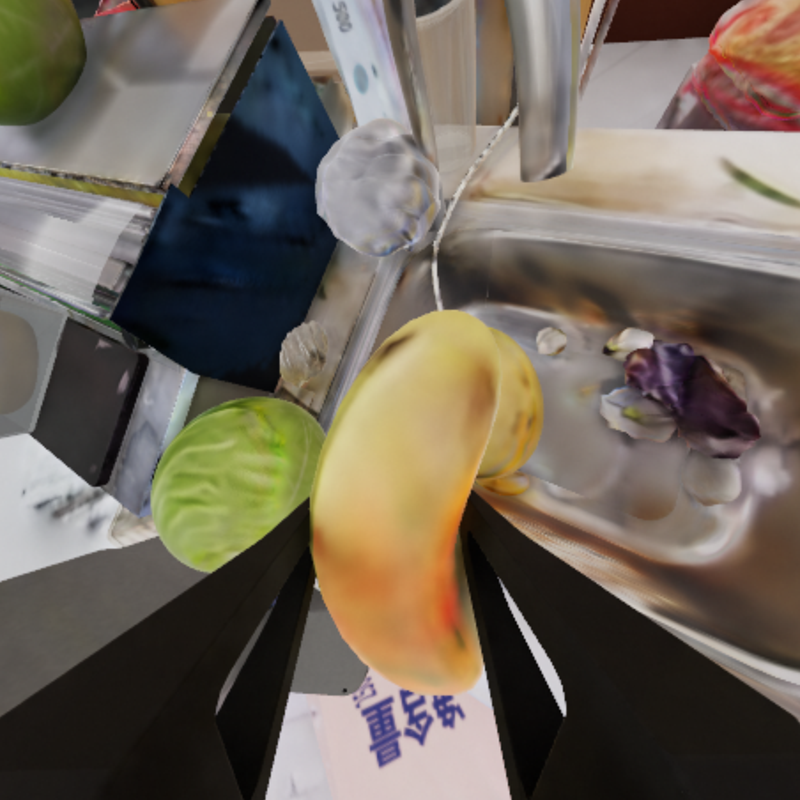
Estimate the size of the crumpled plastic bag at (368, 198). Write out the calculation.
Physical size ≈ 11.3 cm
Edges: (329, 227), (425, 157)
Size in the image = √((425 − 329)² + (227 − 157)²) = 119 px
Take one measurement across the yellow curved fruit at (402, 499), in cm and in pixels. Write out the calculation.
Physical size ≈ 4.4 cm
Edges: (310, 494), (465, 504)
Size in the image = √((465 − 310)² + (504 − 494)²) = 155 px
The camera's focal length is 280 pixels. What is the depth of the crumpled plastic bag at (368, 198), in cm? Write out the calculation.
Distance = focal length × physical size / size in the image = 280 × 11.3 / 119 = 26.6 cm
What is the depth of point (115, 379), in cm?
25.8
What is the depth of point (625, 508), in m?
0.384
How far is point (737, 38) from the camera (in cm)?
52.5
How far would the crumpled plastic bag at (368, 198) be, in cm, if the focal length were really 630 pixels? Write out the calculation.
Distance = focal length × physical size / size in the image = 630 × 11.3 / 119 = 59.8 cm
